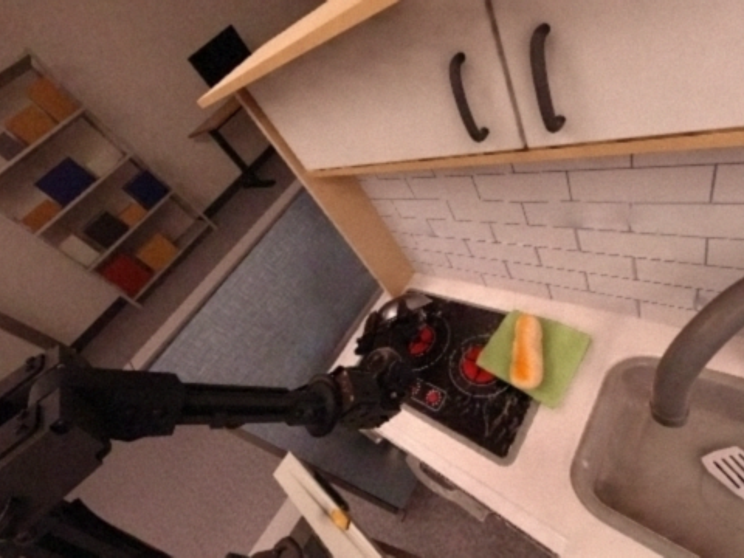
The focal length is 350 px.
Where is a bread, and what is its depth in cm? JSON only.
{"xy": [523, 369], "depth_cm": 41.8}
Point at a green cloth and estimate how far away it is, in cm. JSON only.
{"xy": [555, 372], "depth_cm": 42.4}
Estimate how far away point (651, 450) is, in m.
0.389
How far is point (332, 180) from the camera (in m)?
0.511
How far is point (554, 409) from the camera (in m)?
0.407
